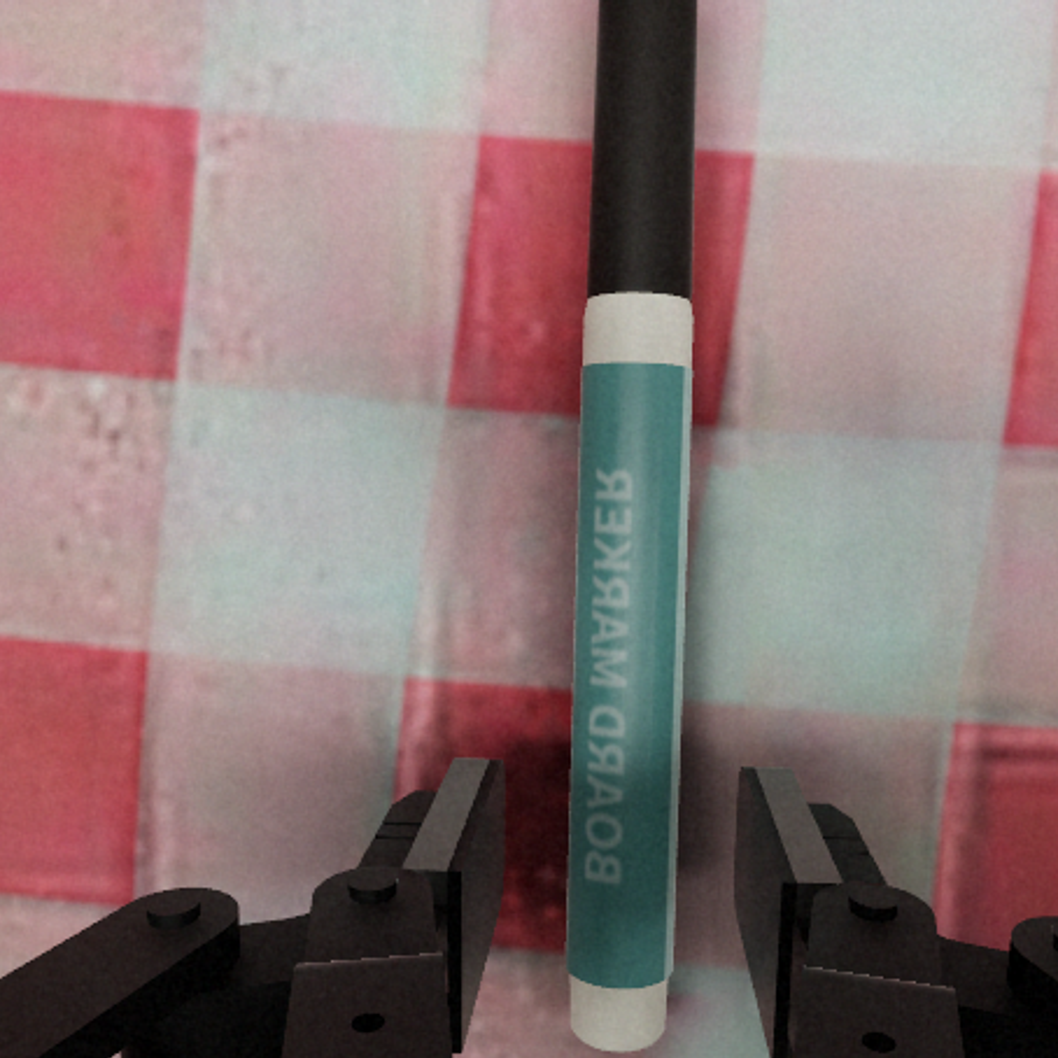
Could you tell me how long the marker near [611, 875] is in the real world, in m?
0.105
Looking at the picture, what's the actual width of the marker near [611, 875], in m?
0.015
